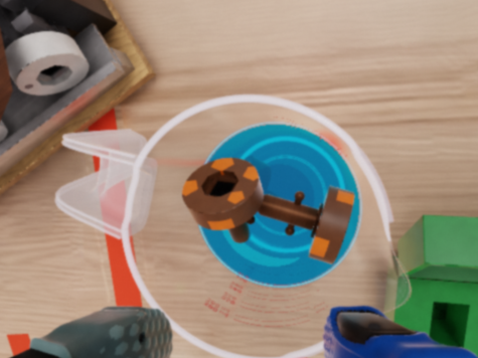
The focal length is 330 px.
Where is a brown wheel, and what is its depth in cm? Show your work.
Position in the image: (234, 198)
Endpoints: (208, 229), (240, 158)
Apparent size = √((240 - 208)² + (229 - 158)²) = 78 px
Physical size ≈ 3.4 cm
Distance from the camera = focal length × physical size / apparent size = 330 × 3.4 / 78 = 14.4 cm
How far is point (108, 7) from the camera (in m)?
0.177
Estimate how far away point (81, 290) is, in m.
0.230
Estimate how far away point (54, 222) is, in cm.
22.2
